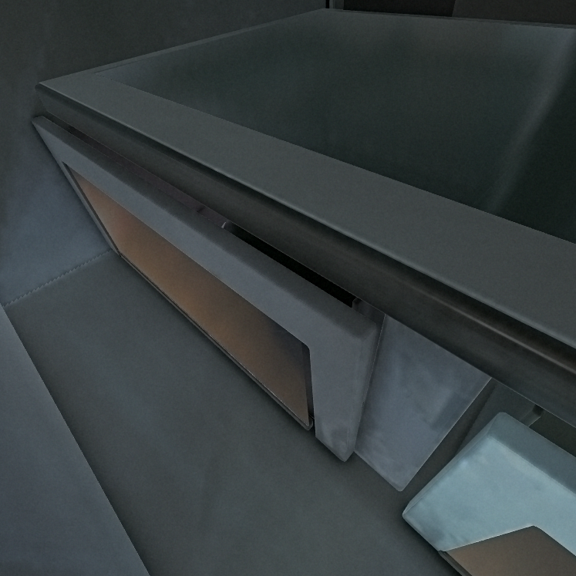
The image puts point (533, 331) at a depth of 10cm.
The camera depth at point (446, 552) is 21cm.
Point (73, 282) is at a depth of 42cm.
